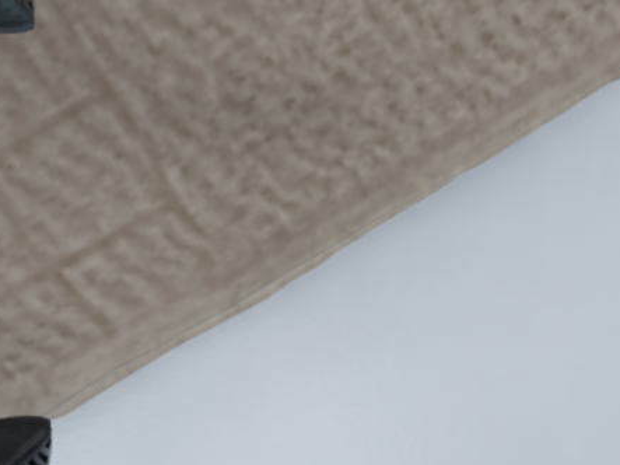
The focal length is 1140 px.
Distance of the point at <287, 184> relative to the point at <140, 203>, in centimetres? A rough figure will do.
3 centimeters
Find the distance between the point at <480, 9> and the camera. Give it in centimetres. A rough figure will do.
27 centimeters
Check: the point at <291, 198> nearer than 19 centimeters to camera? Answer yes or no.
no
Measure the point at <480, 9> to the point at <613, 130>, straight line. Give it in centimetres. A rough figure will do.
5 centimeters
I'm trying to tell which is farther from the camera, the point at <493, 353> or the point at <140, 203>.
the point at <493, 353>
Would you say the point at <296, 10> sits under 16 centimeters away from the camera? Answer yes or no.
no
